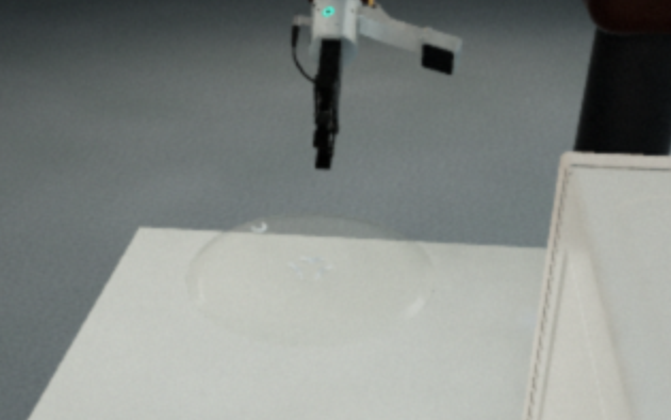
I'm trying to figure out if the surface at 314,367 or the glass turntable @ 316,265 is closer to the camera. Which?
1: the surface at 314,367 2: the glass turntable @ 316,265
=> 1
I'm trying to figure out if the surface at 478,239 or the surface at 113,408 is closer to the camera. Which?
1: the surface at 113,408 2: the surface at 478,239
=> 1
I'm trying to figure out if the surface at 465,414 or the surface at 569,241 is closer to the camera. Which?
1: the surface at 465,414 2: the surface at 569,241
=> 2
I'm trying to figure out if the surface at 508,239 or the surface at 552,363 is closer to the camera. Which?
1: the surface at 552,363 2: the surface at 508,239
=> 1
Say how far the glass turntable @ 316,265 is from the surface at 569,241.
1: 69.3cm 2: 42.1cm
=> 2
